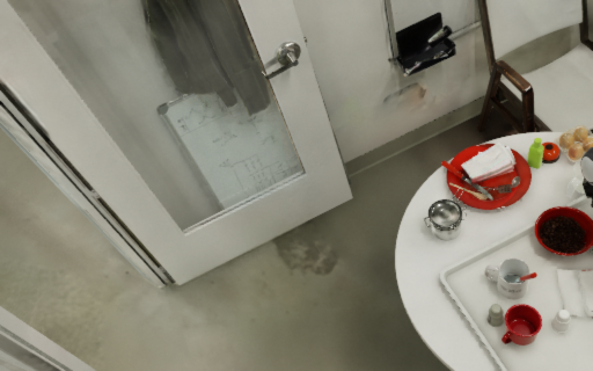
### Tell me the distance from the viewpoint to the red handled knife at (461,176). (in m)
1.97 metres.

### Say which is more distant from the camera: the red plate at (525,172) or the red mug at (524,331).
The red plate.

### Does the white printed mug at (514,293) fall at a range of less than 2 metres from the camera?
Yes.

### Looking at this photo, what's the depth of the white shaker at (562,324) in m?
1.61 metres.

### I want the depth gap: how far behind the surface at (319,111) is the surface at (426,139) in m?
0.62 metres.

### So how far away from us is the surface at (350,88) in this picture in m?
2.60 metres.

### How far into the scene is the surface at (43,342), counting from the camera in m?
1.27 metres.

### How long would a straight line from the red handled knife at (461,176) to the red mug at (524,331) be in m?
0.53 metres.

